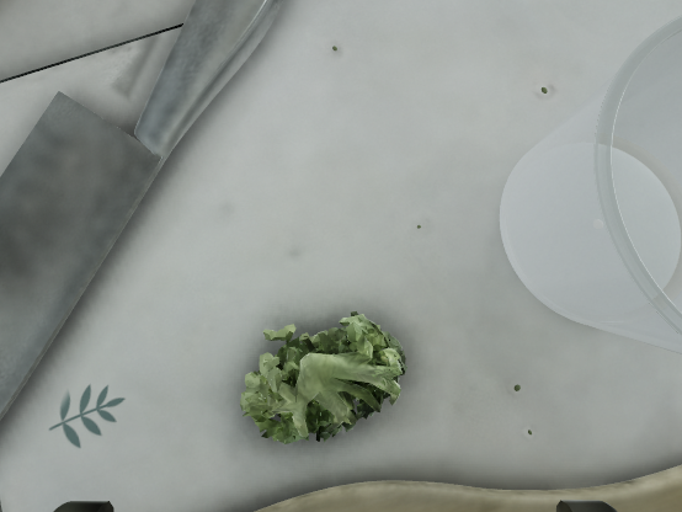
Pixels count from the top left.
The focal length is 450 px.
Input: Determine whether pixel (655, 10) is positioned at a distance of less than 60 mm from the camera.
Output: no
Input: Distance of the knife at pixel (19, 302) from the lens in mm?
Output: roughly 133 mm
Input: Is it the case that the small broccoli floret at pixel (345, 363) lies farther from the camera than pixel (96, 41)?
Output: no
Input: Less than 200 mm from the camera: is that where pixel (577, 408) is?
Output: yes
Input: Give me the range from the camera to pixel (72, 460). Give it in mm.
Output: roughly 137 mm
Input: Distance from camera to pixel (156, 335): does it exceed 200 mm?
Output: no
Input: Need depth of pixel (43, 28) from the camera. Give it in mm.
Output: roughly 150 mm
